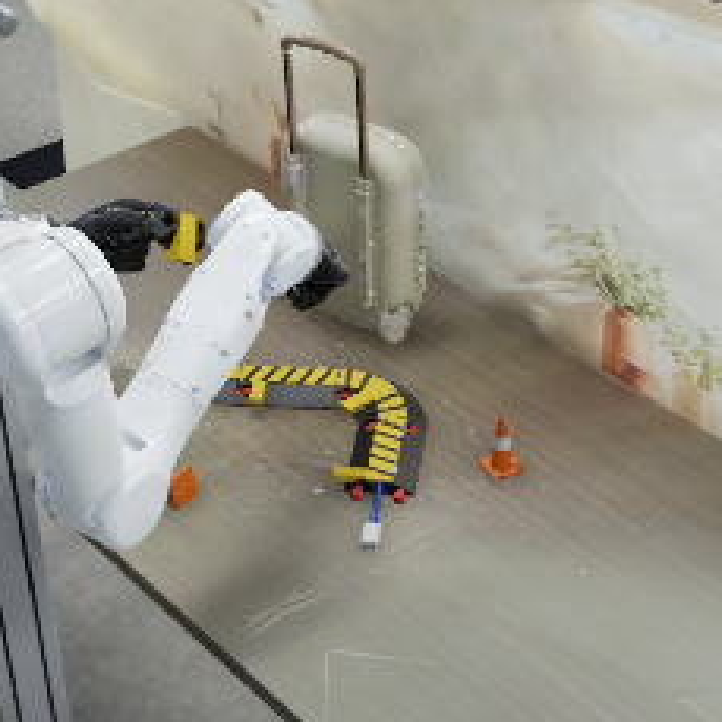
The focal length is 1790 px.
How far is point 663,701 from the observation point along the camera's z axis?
1.899 meters

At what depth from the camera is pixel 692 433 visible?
7.488 feet

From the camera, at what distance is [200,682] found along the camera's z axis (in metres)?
2.963

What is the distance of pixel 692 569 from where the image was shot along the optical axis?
81.54 inches

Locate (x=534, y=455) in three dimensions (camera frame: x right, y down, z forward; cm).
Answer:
(21.5, 11.8, 225.0)

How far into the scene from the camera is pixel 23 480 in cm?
194.8

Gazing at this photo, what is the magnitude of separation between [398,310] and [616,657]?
25.78 inches

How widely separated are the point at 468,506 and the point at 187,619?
378mm

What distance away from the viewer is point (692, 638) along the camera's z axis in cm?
197.7

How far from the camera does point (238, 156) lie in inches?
114.49

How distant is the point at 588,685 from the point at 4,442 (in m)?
0.675

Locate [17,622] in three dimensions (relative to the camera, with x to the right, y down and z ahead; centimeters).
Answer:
(-39.5, 30.1, 203.7)

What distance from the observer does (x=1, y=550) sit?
197.2 centimetres

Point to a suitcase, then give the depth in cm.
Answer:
(379,247), 237.2 cm
